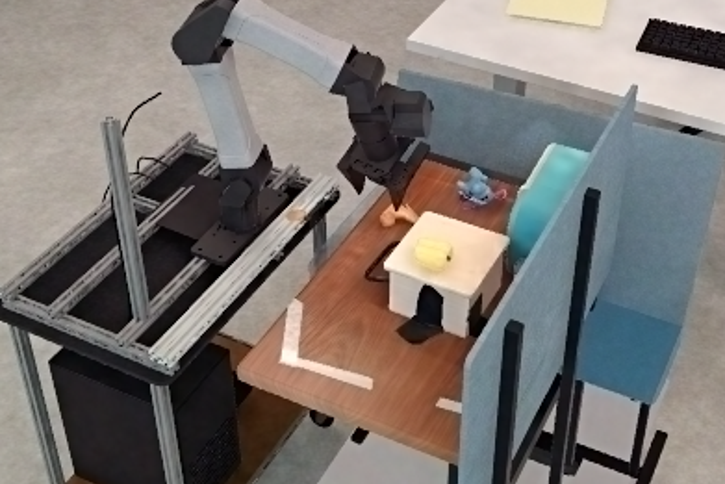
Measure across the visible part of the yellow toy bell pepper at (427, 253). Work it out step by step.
Physical size ≈ 5.6 cm
Edges: (415, 251), (451, 258)
Apparent size = √((451 - 415)² + (258 - 251)²) = 37 px
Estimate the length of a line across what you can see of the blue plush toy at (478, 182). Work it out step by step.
Physical size ≈ 7.1 cm
Edges: (473, 167), (485, 203)
Apparent size = √((485 - 473)² + (203 - 167)²) = 38 px
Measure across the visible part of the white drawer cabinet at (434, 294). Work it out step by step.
Physical size ≈ 20.5 cm
Edges: (419, 344), (459, 220)
Apparent size = √((459 - 419)² + (344 - 220)²) = 130 px
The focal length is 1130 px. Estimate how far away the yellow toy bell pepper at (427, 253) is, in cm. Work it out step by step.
Depth = focal length × physical size / apparent size = 1130 × 5.6 / 37 = 171.0 cm
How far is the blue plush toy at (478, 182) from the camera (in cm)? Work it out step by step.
Depth = focal length × physical size / apparent size = 1130 × 7.1 / 38 = 211.1 cm
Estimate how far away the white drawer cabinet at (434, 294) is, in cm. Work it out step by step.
Depth = focal length × physical size / apparent size = 1130 × 20.5 / 130 = 178.2 cm
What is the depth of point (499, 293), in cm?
181.2
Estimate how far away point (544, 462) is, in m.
2.333
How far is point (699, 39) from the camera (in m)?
2.362
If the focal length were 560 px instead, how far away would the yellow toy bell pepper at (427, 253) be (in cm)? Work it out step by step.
Depth = focal length × physical size / apparent size = 560 × 5.6 / 37 = 84.8 cm
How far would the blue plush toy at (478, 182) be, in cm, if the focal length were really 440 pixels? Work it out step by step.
Depth = focal length × physical size / apparent size = 440 × 7.1 / 38 = 82.2 cm
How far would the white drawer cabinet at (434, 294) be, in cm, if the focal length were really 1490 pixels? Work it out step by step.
Depth = focal length × physical size / apparent size = 1490 × 20.5 / 130 = 235.0 cm
